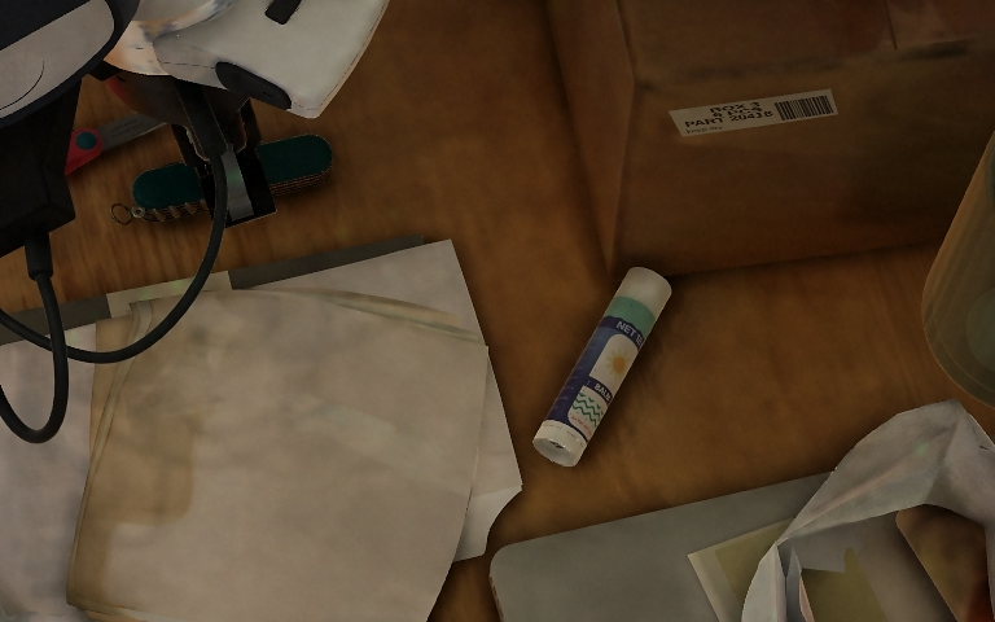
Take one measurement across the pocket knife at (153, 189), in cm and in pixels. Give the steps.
Physical span ≈ 2.4 cm
Opposite edges: (149, 169), (161, 221)
Apparent span = sqrt((161 - 149)^2 + (221 - 169)^2) = 53 px
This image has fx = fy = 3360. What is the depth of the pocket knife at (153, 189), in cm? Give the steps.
Distance from the camera = focal length * physical span / apparent span = 3360 * 2.4 / 53 = 152.2 cm
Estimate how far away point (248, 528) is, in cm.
141.3
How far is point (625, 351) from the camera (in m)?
1.451
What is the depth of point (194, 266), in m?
1.478
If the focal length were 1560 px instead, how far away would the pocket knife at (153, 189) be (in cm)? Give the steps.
Distance from the camera = focal length * physical span / apparent span = 1560 * 2.4 / 53 = 70.6 cm
